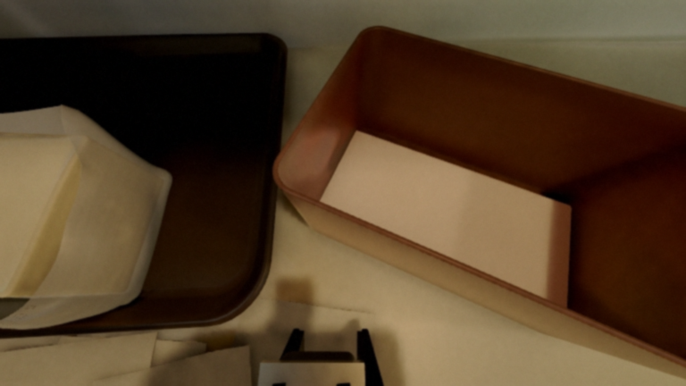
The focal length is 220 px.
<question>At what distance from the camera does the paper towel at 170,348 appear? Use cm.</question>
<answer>The paper towel at 170,348 sits about 15.5cm away.</answer>
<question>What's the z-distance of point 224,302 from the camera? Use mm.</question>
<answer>Looks like 156mm.</answer>
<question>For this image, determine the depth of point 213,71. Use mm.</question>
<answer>That's 259mm.</answer>
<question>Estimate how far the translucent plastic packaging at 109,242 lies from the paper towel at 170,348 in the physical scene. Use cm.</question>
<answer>roughly 8.4cm</answer>
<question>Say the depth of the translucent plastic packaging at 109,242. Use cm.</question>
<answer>I'd estimate 13.5cm.</answer>
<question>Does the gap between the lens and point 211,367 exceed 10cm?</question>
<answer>yes</answer>
